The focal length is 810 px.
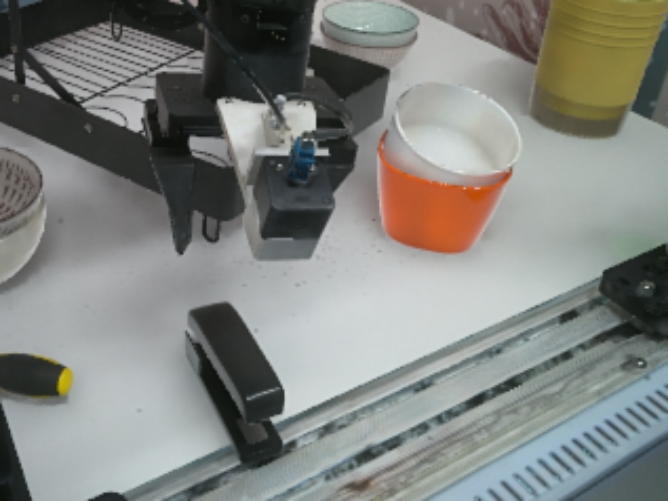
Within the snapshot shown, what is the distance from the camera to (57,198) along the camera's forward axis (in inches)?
27.80

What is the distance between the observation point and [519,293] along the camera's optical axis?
67.1cm

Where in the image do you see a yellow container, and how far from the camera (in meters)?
(591, 55), 0.856 meters

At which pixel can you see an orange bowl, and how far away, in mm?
(403, 207), 674 mm

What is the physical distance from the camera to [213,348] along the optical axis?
0.502 metres

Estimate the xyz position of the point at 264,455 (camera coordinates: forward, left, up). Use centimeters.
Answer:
(49.9, 4.3, -12.5)

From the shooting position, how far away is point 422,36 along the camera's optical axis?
1124mm

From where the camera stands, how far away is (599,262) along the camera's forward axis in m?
0.721

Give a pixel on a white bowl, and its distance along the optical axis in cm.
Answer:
(481, 131), 72.2 cm

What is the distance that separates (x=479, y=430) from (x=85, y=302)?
296 millimetres

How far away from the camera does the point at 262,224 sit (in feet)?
1.229

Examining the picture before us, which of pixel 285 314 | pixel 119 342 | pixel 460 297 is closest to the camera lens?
pixel 119 342

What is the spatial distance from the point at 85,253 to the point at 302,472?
0.270m

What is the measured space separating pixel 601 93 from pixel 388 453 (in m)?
0.523

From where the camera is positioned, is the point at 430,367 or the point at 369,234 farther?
the point at 369,234

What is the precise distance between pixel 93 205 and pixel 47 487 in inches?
11.94

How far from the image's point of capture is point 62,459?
48.0 cm

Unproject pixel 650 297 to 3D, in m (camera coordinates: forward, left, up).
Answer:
(0.641, -0.238, -0.035)

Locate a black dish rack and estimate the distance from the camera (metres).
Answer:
(70, 133), 0.709 metres

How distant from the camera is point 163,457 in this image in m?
0.492

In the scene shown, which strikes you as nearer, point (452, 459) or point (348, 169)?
point (348, 169)
